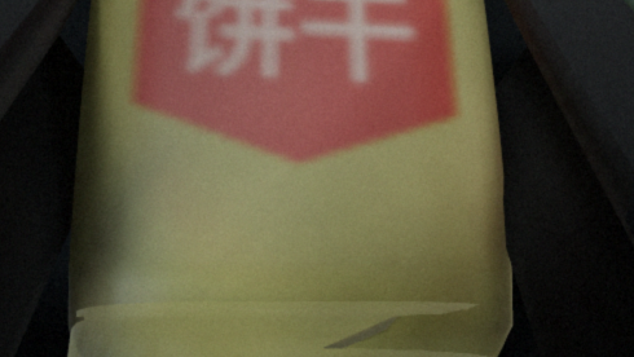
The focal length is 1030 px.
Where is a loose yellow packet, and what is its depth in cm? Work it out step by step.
Location: (277, 25)
Opposite edges: (81, 104), (495, 94)
Apparent size = sqrt((495 - 81)^2 + (104 - 94)^2) = 414 px
Real size ≈ 3.6 cm
Depth = focal length * real size / apparent size = 1030 * 3.6 / 414 = 9.0 cm
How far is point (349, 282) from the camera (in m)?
0.083
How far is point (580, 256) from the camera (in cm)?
7.3
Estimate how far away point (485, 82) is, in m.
0.093
